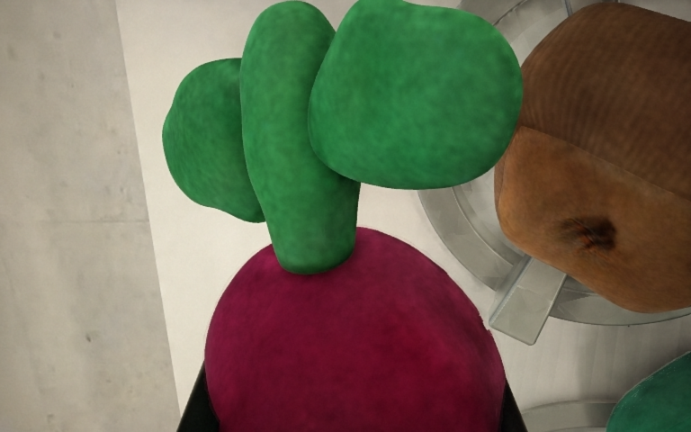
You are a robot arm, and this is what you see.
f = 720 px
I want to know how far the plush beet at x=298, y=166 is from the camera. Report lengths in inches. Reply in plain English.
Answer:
The plush beet at x=298, y=166 has a depth from the camera of 4.5 in.
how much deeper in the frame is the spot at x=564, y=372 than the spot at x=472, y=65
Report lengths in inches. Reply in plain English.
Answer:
Seen from the camera, the spot at x=564, y=372 lies further off than the spot at x=472, y=65 by about 7.3 in.
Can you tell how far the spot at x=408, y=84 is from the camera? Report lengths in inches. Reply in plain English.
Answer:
The camera's distance to the spot at x=408, y=84 comes out to 3.7 in.
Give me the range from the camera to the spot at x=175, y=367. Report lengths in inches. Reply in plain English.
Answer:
From where the picture was taken, the spot at x=175, y=367 is about 12.7 in away.
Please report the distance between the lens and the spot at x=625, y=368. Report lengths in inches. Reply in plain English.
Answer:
The camera's distance to the spot at x=625, y=368 comes out to 10.5 in.
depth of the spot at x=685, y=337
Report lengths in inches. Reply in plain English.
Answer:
The z-distance from the camera to the spot at x=685, y=337 is 10.1 in.
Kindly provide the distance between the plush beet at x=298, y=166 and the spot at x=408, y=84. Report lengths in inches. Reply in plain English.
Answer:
From the plush beet at x=298, y=166 to the spot at x=408, y=84 it is 1.1 in.
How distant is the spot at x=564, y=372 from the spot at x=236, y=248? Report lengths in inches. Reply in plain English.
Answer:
Taking depth into account, the spot at x=236, y=248 and the spot at x=564, y=372 are 5.4 in apart.
